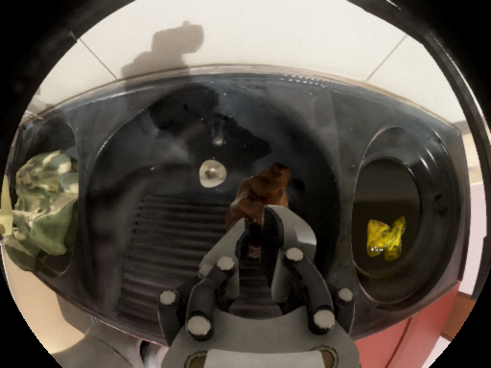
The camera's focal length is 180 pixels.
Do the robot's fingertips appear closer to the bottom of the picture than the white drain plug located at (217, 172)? Yes.
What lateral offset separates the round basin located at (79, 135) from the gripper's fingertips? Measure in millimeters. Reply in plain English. Estimate: 372mm left.
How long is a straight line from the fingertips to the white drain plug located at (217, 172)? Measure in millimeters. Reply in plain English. 277mm, roughly.
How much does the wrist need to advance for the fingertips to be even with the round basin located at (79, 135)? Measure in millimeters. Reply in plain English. Close to 179mm.
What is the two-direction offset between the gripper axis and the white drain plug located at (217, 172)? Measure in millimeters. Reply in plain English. Shift 69mm left and 82mm down.
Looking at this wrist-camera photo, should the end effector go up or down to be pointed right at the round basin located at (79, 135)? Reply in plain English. Should be up.
